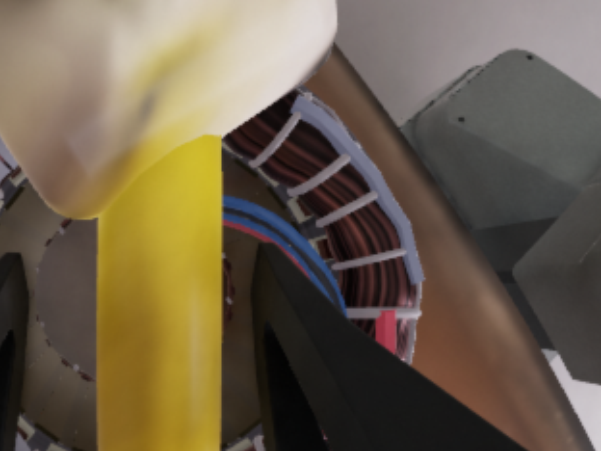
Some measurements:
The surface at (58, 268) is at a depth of 26.4 centimetres.
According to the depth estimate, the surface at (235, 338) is 23.3 centimetres from the camera.
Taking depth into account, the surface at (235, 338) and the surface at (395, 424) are 17.5 centimetres apart.
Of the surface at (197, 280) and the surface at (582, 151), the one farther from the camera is the surface at (582, 151).
